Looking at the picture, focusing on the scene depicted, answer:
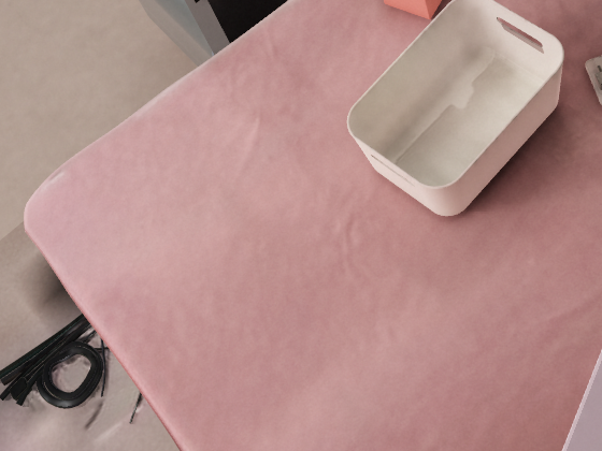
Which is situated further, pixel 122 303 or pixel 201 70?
pixel 201 70

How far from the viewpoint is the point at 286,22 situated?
1705 mm

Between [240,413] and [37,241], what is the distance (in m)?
0.39

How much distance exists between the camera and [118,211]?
1639 millimetres

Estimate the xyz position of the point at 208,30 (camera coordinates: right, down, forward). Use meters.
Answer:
(-0.149, -0.312, 1.954)

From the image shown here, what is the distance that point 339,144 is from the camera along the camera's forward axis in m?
1.60

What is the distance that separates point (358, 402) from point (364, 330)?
0.09m

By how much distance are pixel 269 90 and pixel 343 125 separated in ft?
0.40

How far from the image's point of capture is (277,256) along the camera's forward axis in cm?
155.5

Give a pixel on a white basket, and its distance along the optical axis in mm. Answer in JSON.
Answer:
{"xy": [472, 87], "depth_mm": 1589}

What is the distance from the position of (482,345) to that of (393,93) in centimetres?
33.2

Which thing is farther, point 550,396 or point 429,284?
point 429,284

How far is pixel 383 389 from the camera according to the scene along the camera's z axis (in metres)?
1.45

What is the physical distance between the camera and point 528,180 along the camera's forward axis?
4.980ft

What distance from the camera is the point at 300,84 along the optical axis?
1656 millimetres

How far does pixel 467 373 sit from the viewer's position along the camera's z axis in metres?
1.43

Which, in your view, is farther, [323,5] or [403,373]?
[323,5]

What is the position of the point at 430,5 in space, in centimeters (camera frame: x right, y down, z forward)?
(17.2, -29.2, 163.2)
